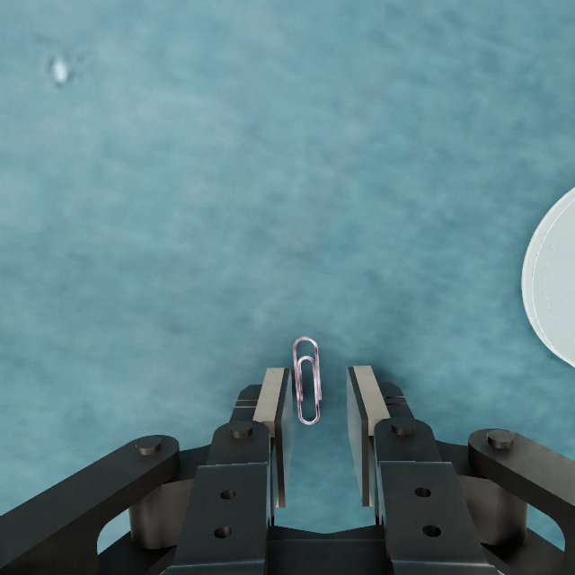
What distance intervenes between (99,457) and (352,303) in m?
0.097

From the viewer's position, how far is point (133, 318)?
0.536ft

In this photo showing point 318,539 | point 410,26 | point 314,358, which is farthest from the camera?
point 314,358

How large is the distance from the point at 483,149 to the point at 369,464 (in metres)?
0.090

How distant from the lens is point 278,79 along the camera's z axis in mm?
146

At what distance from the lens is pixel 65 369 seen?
0.168 meters

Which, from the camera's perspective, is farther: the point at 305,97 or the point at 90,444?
the point at 90,444

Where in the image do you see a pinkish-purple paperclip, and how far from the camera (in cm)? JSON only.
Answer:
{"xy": [311, 340], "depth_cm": 16.0}

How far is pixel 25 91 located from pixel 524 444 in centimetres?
15.5

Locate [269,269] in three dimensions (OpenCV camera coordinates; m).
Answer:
(-0.005, -0.005, 0.158)

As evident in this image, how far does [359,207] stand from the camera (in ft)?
0.501

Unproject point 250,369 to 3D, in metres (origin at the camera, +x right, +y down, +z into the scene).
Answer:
(-0.012, 0.025, 0.165)

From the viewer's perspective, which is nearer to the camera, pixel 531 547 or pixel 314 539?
pixel 314 539

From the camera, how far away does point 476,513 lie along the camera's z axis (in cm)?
10.4

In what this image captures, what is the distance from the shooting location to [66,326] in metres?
0.165

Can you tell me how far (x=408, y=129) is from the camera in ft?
0.484

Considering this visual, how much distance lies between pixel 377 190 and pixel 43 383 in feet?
0.393

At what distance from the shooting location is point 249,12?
0.469ft
